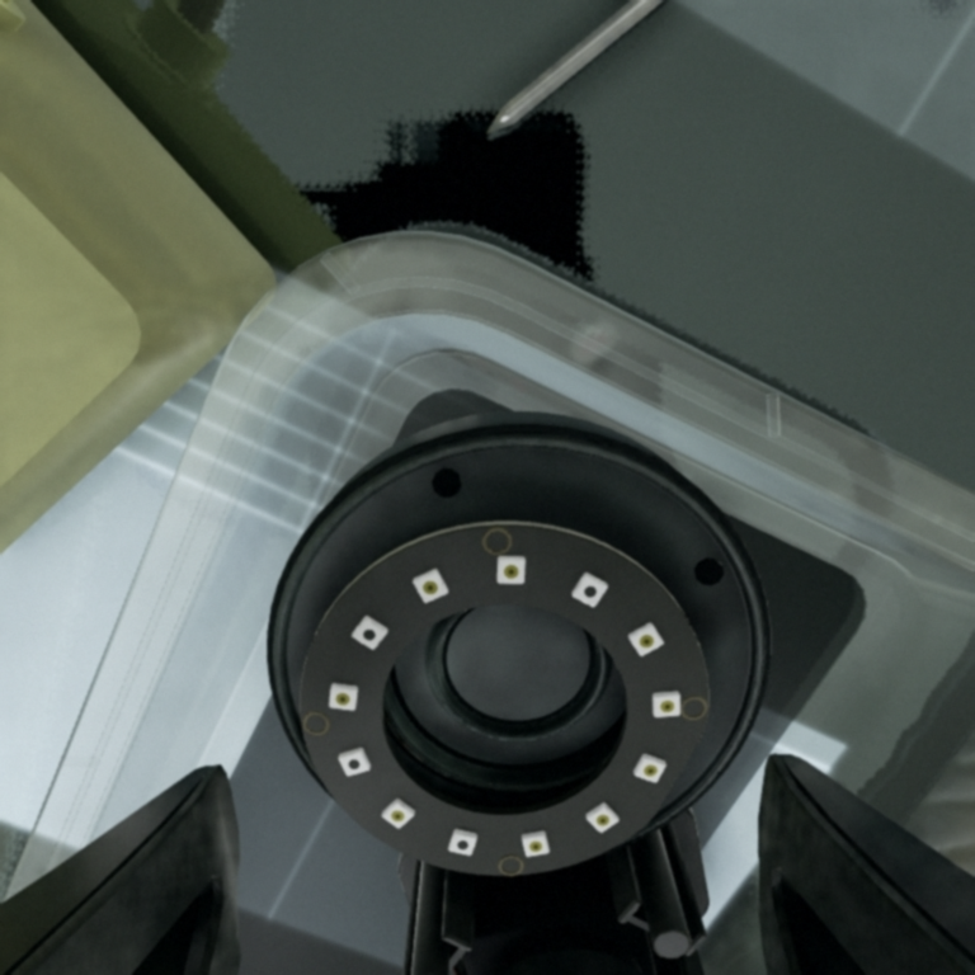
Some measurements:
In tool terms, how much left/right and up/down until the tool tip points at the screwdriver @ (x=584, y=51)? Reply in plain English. That's 1.2 centimetres to the right and 8.4 centimetres up.
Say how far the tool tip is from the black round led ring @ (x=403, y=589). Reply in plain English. Looks like 2.9 centimetres.
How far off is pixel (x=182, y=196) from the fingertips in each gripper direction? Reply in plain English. Travel 3.7 centimetres to the left, 6.7 centimetres up and 3.0 centimetres forward.
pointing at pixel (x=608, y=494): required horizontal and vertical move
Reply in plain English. Adjust 1.6 centimetres to the right and 2.9 centimetres up.
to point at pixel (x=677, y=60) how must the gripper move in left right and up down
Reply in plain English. Jog 2.6 centimetres to the right and 8.3 centimetres up.
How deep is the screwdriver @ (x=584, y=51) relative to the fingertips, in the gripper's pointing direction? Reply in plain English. Around 4.7 centimetres forward.
